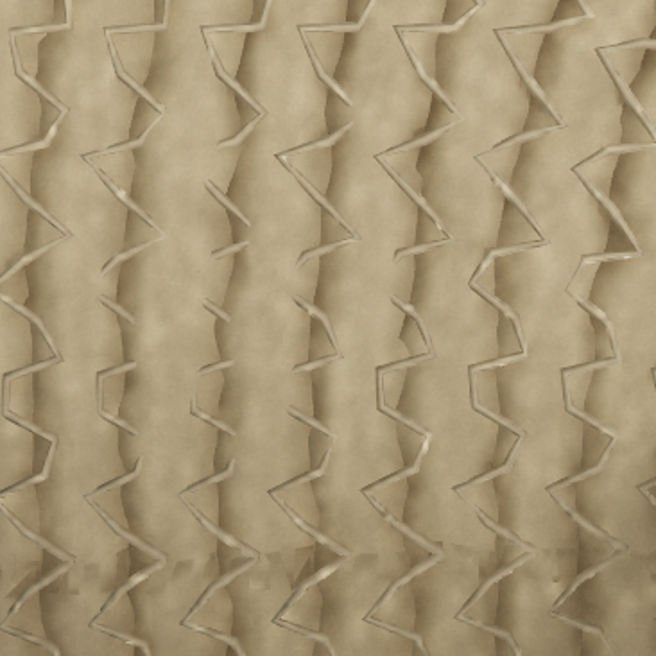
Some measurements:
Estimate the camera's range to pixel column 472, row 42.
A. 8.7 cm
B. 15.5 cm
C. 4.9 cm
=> A. 8.7 cm
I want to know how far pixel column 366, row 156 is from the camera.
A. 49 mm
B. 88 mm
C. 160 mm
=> B. 88 mm
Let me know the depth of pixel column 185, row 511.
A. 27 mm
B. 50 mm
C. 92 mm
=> C. 92 mm
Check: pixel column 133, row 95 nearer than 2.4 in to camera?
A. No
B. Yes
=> A. No
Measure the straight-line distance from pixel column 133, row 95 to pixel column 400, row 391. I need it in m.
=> 0.030 m
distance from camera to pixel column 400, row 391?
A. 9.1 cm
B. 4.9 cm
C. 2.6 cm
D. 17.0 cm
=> A. 9.1 cm
